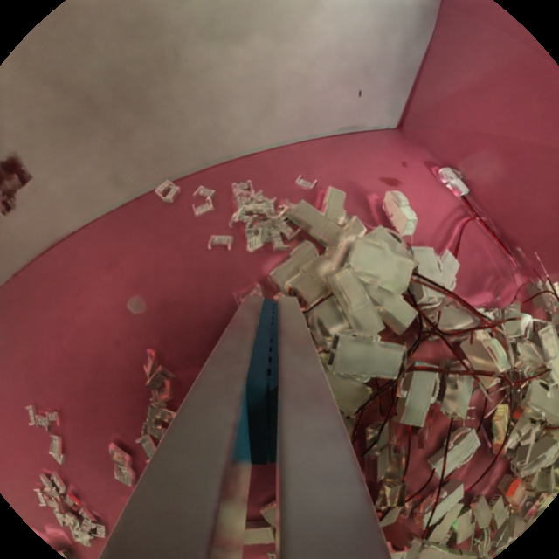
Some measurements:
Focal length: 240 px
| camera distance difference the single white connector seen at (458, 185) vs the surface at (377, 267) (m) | 0.051 |
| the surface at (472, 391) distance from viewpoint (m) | 0.075 |
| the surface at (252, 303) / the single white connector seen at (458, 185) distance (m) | 0.178 |
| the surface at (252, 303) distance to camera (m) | 0.070 |
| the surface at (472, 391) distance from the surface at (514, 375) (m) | 0.052 |
